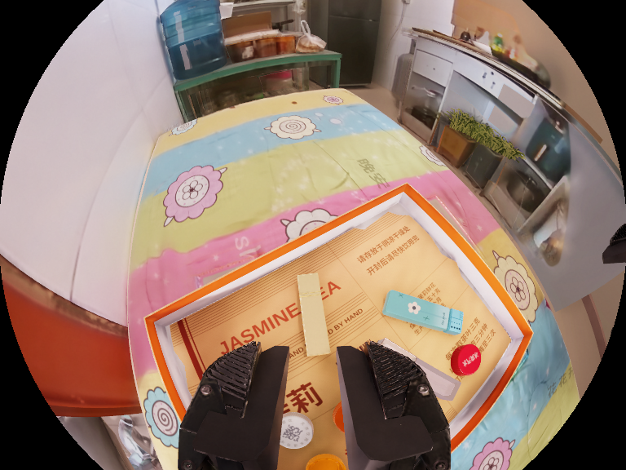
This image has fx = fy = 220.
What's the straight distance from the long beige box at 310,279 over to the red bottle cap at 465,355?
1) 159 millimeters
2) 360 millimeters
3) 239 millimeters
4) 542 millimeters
1)
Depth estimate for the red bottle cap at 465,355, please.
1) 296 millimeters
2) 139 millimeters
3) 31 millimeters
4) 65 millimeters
2)
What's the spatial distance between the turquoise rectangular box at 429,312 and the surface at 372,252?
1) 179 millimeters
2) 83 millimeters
2)
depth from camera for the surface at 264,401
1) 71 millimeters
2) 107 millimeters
1)
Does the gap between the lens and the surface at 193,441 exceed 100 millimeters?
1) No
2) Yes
1)
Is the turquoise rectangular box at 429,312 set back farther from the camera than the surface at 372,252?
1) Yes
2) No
2)
